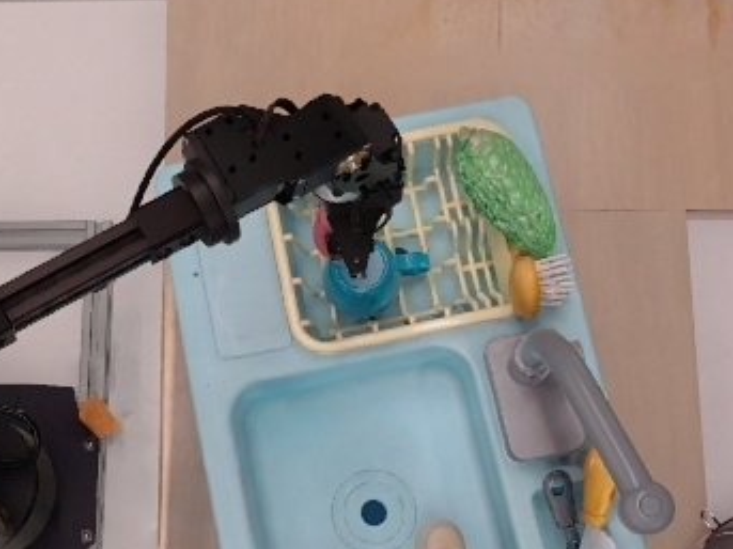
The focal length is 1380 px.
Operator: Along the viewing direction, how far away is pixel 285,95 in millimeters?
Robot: 1093 mm
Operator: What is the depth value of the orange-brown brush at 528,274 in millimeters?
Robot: 908 mm
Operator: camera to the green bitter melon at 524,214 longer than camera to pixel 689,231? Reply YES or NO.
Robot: NO
